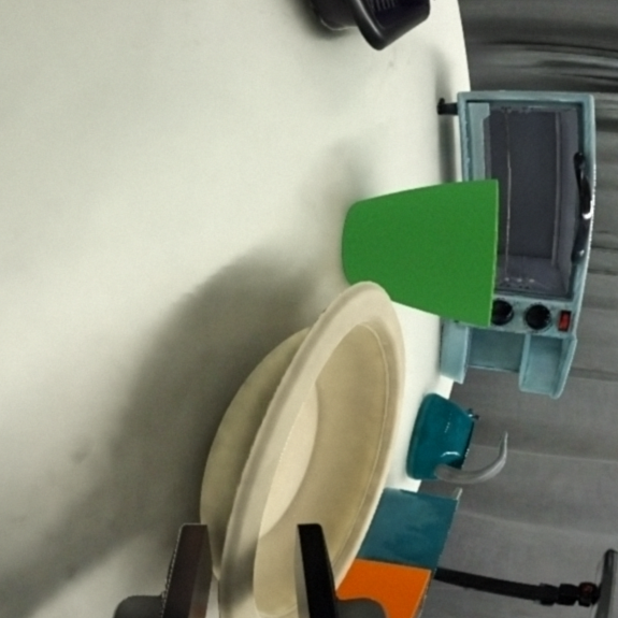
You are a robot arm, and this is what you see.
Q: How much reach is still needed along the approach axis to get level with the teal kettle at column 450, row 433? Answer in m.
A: 0.322 m
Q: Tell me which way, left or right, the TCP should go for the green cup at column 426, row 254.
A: Right
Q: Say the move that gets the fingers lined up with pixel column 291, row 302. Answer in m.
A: Right: 0.015 m and up: 0.054 m
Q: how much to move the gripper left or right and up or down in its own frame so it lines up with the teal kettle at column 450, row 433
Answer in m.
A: Right: 0.236 m and down: 0.173 m
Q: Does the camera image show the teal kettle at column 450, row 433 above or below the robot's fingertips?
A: Above
